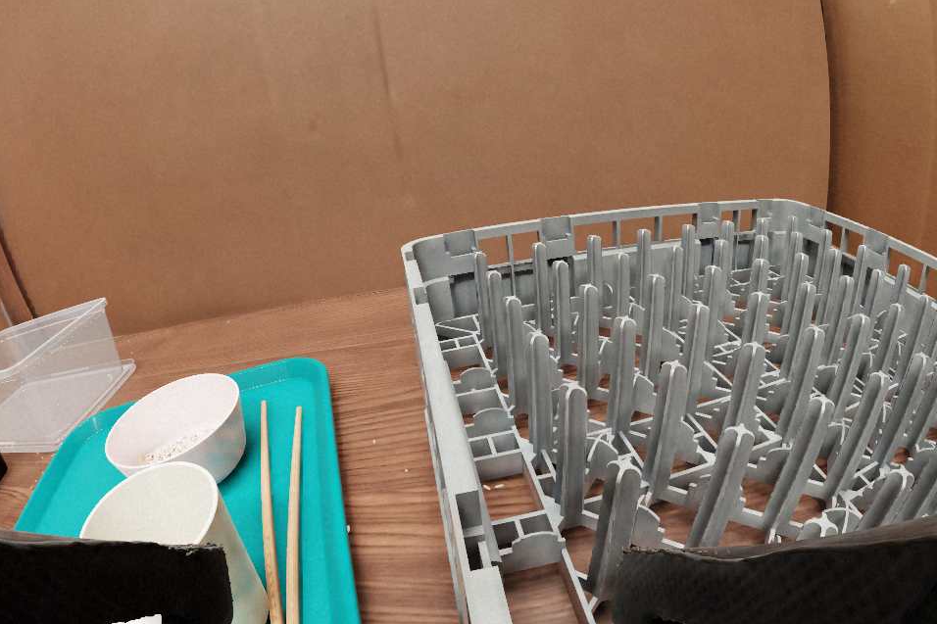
The left/right displacement of the pale pink bowl seen at (200,408) relative to the tool tip is 20 centimeters left.
The forward offset of the pale pink bowl seen at (200,408) from the gripper's fingertips along the gripper's pointing direction is 30 centimeters.
Horizontally, the grey dishwasher rack seen at (903,363) is offset from the gripper to the right.
From the look of it, the grey dishwasher rack seen at (903,363) is 23 centimeters from the camera.
The off-center distance of the spot at (399,404) from the gripper centerline is 3 centimeters left.
The fingertips would draw level with the spot at (879,287) after a forward move of 18 centimeters.
The gripper's remaining advance to be level with the spot at (399,404) is 31 centimeters.
